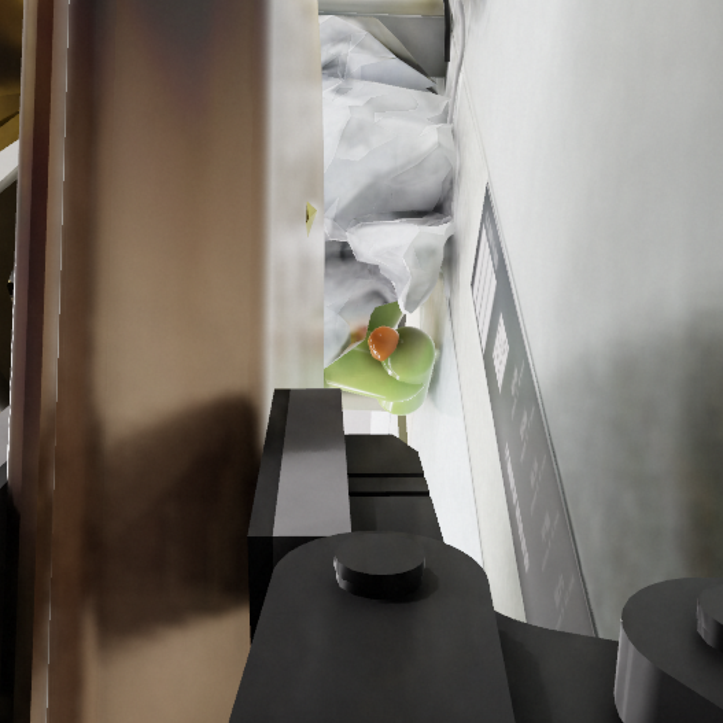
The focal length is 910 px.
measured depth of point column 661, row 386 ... 18.5 centimetres
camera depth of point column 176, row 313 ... 8.8 centimetres
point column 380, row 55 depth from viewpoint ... 52.5 centimetres
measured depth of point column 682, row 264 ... 17.7 centimetres
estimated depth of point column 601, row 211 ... 23.1 centimetres
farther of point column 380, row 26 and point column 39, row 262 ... Point column 380, row 26
